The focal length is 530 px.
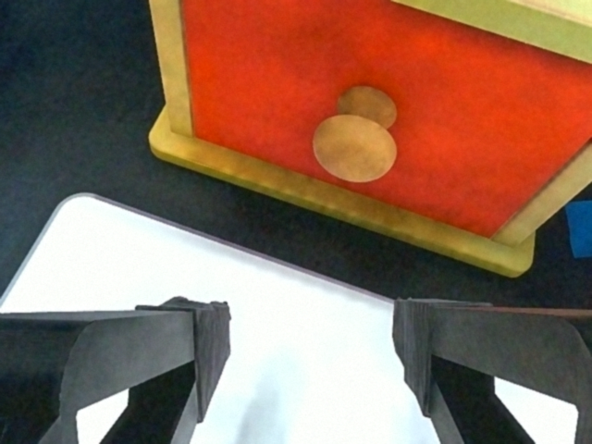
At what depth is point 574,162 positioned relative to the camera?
14.9cm

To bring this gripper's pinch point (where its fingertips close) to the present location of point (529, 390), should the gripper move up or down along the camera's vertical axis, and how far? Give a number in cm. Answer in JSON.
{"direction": "down", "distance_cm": 3.2}

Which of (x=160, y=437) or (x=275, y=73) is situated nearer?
(x=160, y=437)

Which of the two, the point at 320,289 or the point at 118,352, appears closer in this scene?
the point at 118,352

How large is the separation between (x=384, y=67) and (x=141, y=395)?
10.0 centimetres

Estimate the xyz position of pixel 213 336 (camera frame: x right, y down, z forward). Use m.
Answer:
(-0.017, 0.024, 0.111)

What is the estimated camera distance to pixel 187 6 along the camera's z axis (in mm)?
146

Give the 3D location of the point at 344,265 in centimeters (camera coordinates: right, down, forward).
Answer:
(1.8, 1.6, 19.3)

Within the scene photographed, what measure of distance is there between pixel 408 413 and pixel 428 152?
82mm

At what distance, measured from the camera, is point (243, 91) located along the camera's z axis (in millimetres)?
169

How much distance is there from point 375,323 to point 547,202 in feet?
0.220

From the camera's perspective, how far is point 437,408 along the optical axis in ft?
0.346

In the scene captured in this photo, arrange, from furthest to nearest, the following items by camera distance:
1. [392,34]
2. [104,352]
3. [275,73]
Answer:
[275,73] → [392,34] → [104,352]

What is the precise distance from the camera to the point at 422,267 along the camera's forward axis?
19.6 cm

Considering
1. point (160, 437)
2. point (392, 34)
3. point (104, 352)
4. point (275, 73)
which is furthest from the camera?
point (275, 73)

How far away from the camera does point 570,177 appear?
6.08 inches

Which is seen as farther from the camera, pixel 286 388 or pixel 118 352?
pixel 286 388

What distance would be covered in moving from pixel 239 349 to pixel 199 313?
69 millimetres

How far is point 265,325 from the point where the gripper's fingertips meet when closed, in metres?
0.043

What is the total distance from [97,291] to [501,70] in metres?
0.136

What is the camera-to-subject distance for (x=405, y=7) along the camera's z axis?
125mm

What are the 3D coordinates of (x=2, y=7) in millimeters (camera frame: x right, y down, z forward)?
(-126, -92, 228)

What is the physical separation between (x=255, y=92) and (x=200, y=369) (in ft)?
0.304

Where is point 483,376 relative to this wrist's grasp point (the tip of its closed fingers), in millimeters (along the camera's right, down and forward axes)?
(34, 8, -27)

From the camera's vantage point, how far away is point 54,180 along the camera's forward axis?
19.4 centimetres

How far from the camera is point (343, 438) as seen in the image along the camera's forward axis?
161mm

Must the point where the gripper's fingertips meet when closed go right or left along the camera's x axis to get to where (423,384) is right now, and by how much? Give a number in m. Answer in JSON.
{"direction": "right", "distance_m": 0.022}
